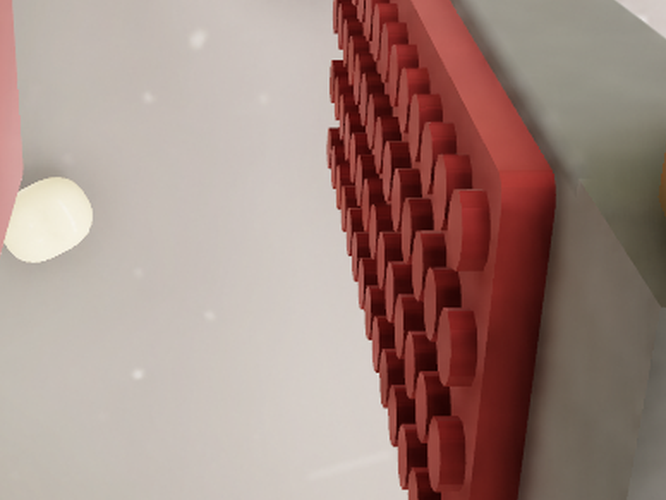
Still short of the small cream tooth after the jaws advance 8 cm straight ahead?
=> nope
With depth held fixed, what translation aligns the gripper with the small cream tooth? (in cm) Roughly is fine. Leave out the unit. Use signs: + is right and down.
=> (-1, 3)
